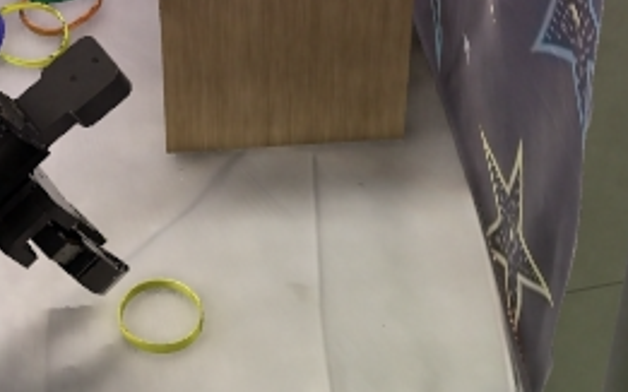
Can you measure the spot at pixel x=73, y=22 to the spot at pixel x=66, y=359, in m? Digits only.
0.35

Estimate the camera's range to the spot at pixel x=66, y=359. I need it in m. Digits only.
1.90

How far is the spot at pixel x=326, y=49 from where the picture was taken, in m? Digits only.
1.95

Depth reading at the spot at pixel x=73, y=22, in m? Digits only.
2.11

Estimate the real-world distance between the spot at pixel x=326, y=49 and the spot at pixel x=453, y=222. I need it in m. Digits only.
0.18

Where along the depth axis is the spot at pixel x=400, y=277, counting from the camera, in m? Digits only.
1.96

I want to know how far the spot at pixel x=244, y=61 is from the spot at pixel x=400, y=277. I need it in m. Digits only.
0.22

